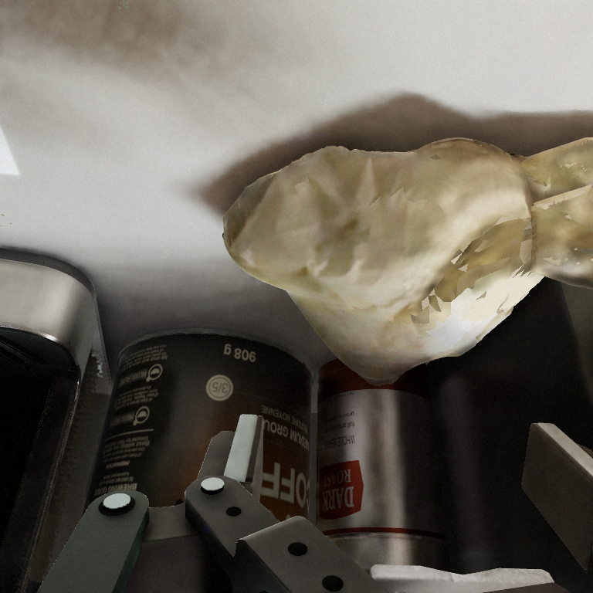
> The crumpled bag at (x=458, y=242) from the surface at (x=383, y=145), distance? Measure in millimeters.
~57 millimeters
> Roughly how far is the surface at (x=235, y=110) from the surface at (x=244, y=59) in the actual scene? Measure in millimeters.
~23 millimeters
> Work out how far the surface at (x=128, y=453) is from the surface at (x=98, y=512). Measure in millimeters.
~236 millimeters
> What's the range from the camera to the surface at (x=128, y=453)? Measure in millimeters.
~322 millimeters
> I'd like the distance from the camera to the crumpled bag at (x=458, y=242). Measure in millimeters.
~190 millimeters
